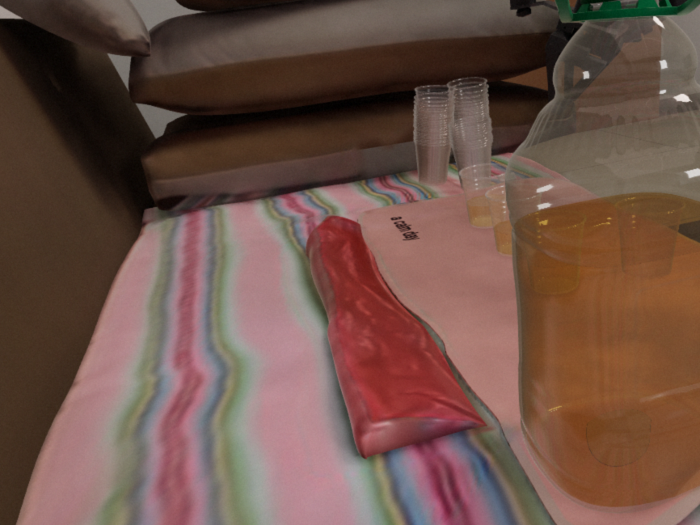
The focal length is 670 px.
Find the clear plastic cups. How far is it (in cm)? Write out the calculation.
Position in the image: (444, 92)
Opposite edges: (416, 93), (454, 93)
Size in pixels = 454 - 416 = 38 px
Real size ≈ 6.0 cm
Distance from the camera = focal length · real size / size in pixels = 670 · 6.0 / 38 = 105.8 cm
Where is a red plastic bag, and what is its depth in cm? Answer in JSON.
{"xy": [371, 345], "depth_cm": 59.5}
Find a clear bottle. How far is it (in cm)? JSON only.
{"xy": [644, 402], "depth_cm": 35.9}
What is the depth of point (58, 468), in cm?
50.4
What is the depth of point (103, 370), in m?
0.651
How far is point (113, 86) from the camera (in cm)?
150.0
